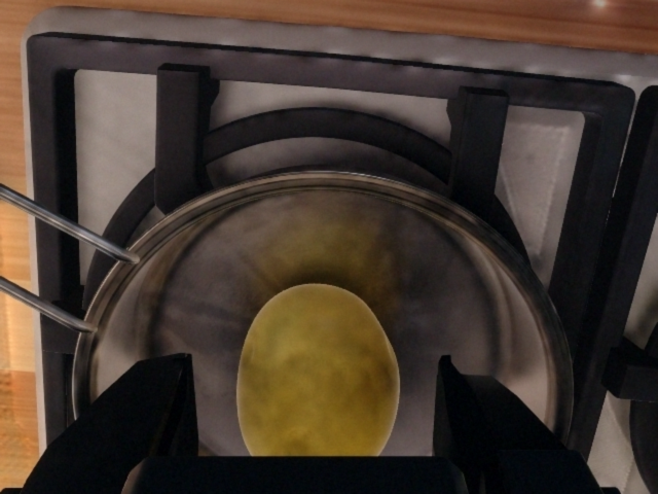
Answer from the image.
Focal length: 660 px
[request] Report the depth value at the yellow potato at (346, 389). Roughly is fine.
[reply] Roughly 12 centimetres.
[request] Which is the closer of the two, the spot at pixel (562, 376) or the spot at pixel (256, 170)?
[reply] The spot at pixel (562, 376).
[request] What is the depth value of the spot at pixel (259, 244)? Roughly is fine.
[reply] Roughly 15 centimetres.
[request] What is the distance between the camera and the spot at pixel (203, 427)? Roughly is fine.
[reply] Roughly 16 centimetres.
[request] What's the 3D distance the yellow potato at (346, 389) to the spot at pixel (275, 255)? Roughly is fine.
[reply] Roughly 4 centimetres.
